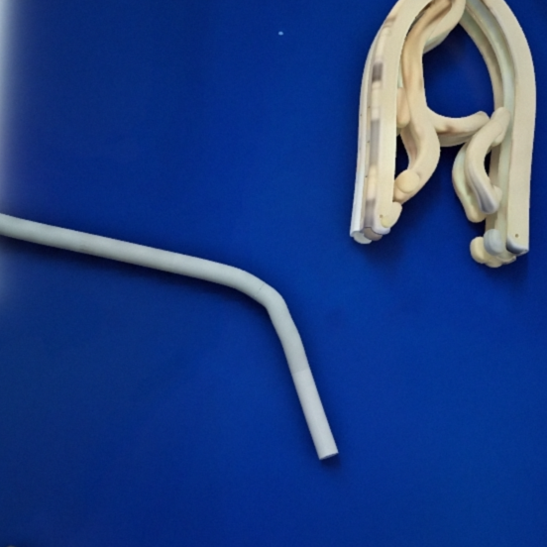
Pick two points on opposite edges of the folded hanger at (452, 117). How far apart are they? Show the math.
Real size ≈ 7.1 cm
Opposite edges: (366, 112), (534, 122)
Size in the image = sqrt((534 - 366)^2 + (122 - 112)^2) = 168 px
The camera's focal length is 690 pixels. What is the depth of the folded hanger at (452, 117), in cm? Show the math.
Depth = focal length * real size / size in the image = 690 * 7.1 / 168 = 29.2 cm
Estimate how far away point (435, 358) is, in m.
0.282
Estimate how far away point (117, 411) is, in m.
0.264
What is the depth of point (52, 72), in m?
0.290
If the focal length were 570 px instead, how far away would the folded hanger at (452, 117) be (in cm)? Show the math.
Depth = focal length * real size / size in the image = 570 * 7.1 / 168 = 24.1 cm
